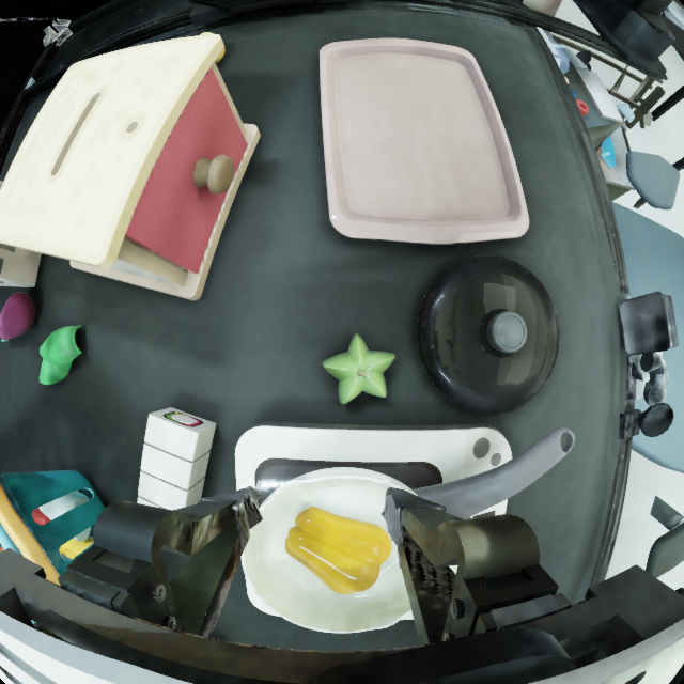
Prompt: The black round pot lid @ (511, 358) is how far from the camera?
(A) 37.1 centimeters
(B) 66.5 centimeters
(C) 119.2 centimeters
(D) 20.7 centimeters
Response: (D) 20.7 centimeters

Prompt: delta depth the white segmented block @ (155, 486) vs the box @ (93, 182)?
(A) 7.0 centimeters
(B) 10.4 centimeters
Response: (A) 7.0 centimeters

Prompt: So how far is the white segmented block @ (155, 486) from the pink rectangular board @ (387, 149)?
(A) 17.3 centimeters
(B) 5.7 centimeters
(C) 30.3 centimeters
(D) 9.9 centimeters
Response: (C) 30.3 centimeters

